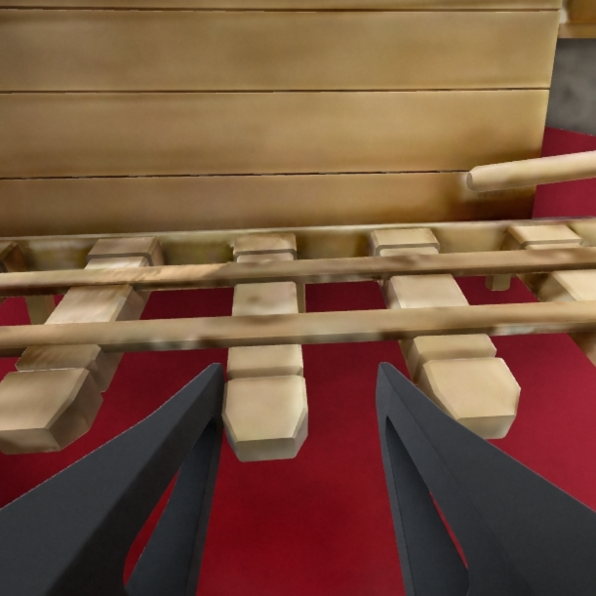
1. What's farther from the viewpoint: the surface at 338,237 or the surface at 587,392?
the surface at 587,392
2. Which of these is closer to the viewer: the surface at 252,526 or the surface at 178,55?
the surface at 178,55
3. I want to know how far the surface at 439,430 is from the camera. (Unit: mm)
74 mm
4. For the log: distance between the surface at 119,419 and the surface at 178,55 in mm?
222 mm
